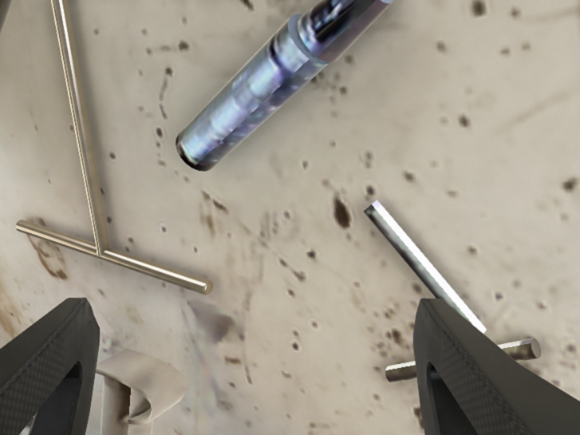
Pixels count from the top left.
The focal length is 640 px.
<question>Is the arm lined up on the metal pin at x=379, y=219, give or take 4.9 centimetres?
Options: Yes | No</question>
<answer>No</answer>
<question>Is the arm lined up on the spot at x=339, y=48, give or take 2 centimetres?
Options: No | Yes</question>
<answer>No</answer>
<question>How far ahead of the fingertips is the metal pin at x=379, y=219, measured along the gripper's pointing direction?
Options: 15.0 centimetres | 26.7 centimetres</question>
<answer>15.0 centimetres</answer>
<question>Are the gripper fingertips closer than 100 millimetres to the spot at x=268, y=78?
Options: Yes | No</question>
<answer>No</answer>
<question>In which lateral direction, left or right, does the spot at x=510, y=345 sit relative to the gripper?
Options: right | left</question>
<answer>right</answer>
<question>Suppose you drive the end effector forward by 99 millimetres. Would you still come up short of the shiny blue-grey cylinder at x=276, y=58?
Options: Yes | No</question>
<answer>Yes</answer>
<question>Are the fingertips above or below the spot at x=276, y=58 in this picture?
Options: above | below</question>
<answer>below</answer>
